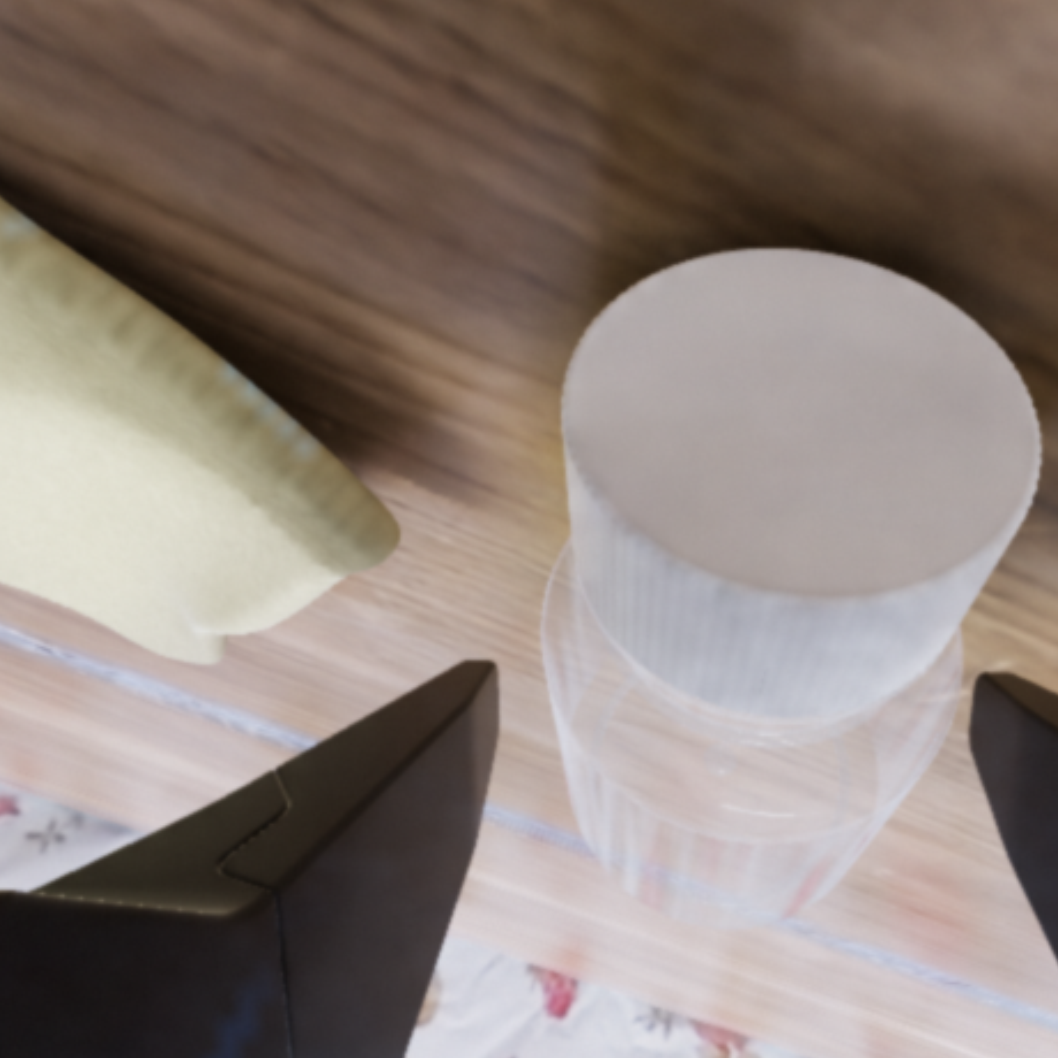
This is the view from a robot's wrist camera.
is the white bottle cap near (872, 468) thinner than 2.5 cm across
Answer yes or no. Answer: No.
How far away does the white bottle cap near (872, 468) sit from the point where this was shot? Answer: 6.2 cm.
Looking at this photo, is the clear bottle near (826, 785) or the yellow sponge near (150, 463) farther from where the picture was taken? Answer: The yellow sponge.
